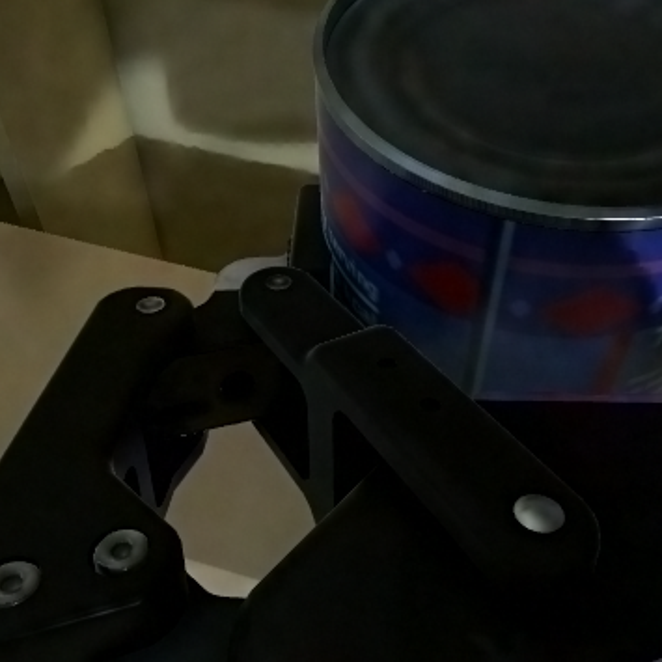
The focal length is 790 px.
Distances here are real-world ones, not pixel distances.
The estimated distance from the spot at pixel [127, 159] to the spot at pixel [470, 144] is 13.8 inches.
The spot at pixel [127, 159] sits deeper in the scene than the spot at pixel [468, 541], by 13.6 inches.
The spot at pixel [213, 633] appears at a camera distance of 3.2 inches.
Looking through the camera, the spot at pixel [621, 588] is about 3.0 inches away.
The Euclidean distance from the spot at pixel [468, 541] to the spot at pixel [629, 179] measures 2.0 inches.
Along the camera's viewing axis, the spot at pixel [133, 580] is 3.0 inches out.
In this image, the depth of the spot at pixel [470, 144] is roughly 4.1 inches.
